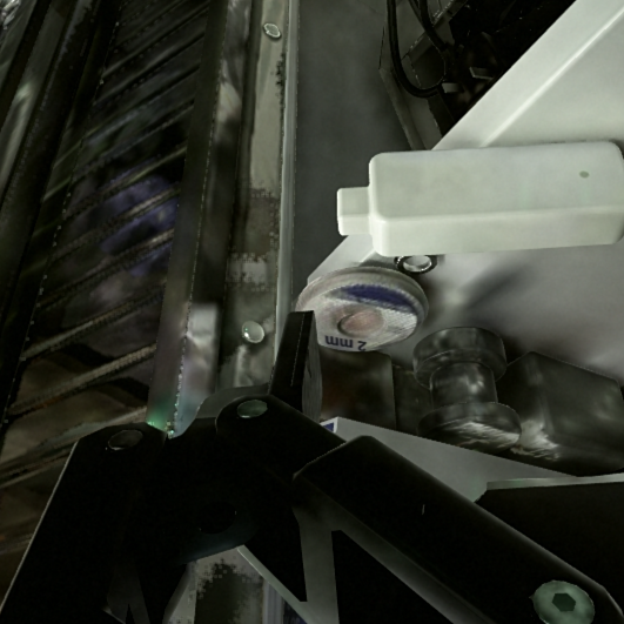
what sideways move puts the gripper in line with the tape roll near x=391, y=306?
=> Left 2.2 cm.
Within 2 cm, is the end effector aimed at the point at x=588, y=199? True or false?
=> False.
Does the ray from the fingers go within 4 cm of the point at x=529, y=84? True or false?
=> False.
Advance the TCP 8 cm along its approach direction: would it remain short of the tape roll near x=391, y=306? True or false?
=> False.
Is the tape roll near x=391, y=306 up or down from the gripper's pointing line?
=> Down.
